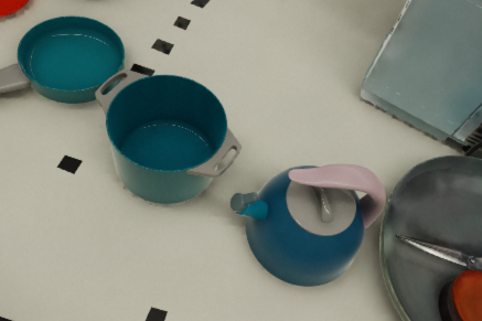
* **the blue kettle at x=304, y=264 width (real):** 147 millimetres
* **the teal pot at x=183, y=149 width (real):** 117 millimetres
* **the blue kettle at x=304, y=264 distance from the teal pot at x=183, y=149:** 191 millimetres
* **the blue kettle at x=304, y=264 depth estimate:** 443 millimetres
